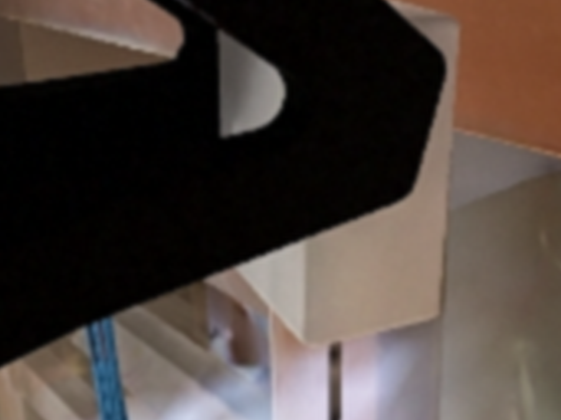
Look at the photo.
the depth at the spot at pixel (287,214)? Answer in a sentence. The depth is 2.8 inches.
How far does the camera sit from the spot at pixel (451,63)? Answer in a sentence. The depth is 3.1 inches.
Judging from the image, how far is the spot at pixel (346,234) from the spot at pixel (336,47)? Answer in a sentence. The distance is about 0.8 inches.
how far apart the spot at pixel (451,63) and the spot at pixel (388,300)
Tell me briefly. Looks like 1.0 inches.
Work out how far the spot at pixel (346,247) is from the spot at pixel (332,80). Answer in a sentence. My estimate is 0.8 inches.
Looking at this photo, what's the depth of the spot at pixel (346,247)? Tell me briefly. Close to 3.2 inches.
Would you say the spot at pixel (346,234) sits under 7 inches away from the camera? yep
